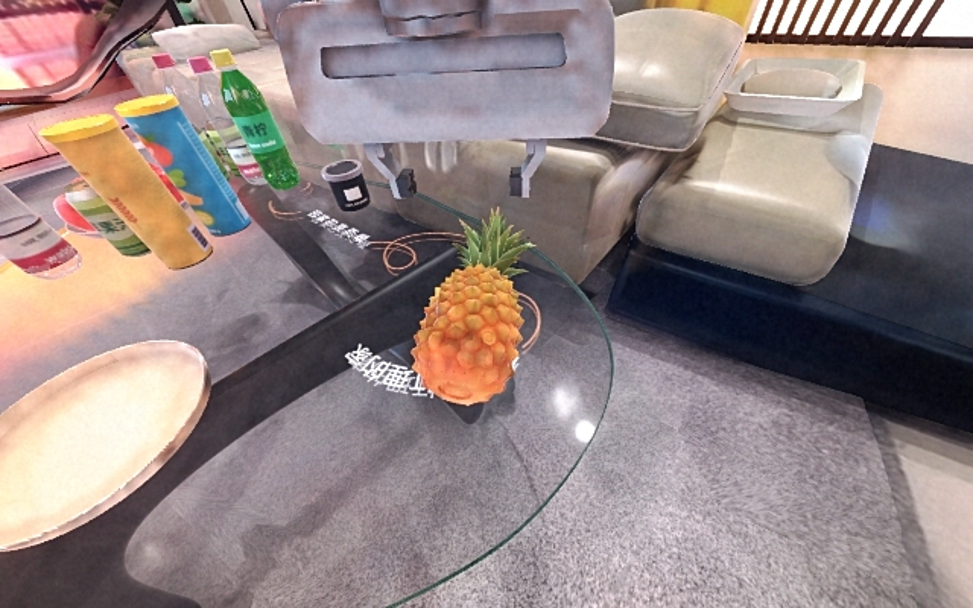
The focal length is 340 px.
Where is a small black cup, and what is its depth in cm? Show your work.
Pixel: (356, 192)
Opposite edges: (339, 161), (355, 211)
Size in pixels = sqrt((355 - 339)**2 + (211 - 161)**2) = 52 px
True size ~ 9.3 cm
Depth = focal length * true size / size in pixels = 340 * 9.3 / 52 = 60.8 cm
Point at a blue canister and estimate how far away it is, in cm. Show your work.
Pixel: (171, 133)
Opposite edges: (167, 177), (206, 147)
Size in pixels = sqrt((206 - 167)**2 + (177 - 147)**2) = 49 px
True size ~ 7.1 cm
Depth = focal length * true size / size in pixels = 340 * 7.1 / 49 = 49.3 cm
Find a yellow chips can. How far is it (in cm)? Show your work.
Pixel: (120, 166)
Opposite edges: (111, 206), (151, 167)
Size in pixels = sqrt((151 - 111)**2 + (206 - 167)**2) = 56 px
True size ~ 7.1 cm
Depth = focal length * true size / size in pixels = 340 * 7.1 / 56 = 43.1 cm
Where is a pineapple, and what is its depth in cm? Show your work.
Pixel: (464, 306)
Opposite edges: (436, 296), (519, 314)
Size in pixels = sqrt((519 - 436)**2 + (314 - 296)**2) = 85 px
True size ~ 7.9 cm
Depth = focal length * true size / size in pixels = 340 * 7.9 / 85 = 31.6 cm
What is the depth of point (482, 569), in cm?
54.1
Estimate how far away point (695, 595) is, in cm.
50.1
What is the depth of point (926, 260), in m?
0.689
